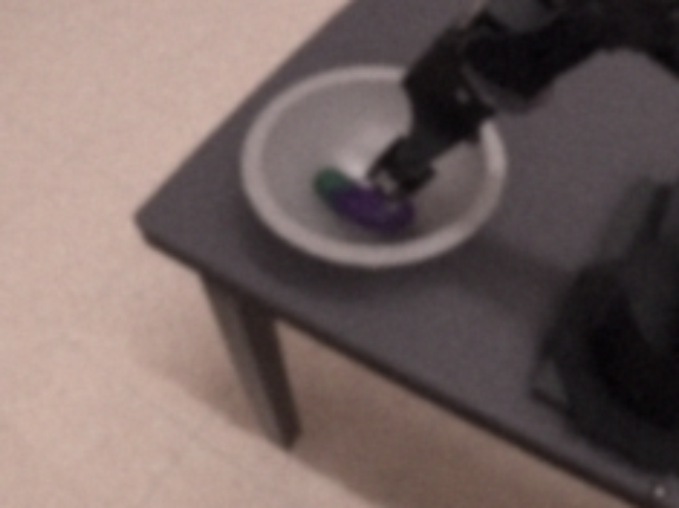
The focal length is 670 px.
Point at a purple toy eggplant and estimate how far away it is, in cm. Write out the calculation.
Position in the image: (388, 217)
Edge pixels: (312, 183), (410, 224)
Size in the image = √((410 - 312)² + (224 - 183)²) = 106 px
Real size ≈ 7.6 cm
Distance from the camera = focal length × real size / size in the image = 670 × 7.6 / 106 = 48.0 cm
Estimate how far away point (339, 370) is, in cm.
106.0
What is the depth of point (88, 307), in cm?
109.3
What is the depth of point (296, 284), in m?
0.45
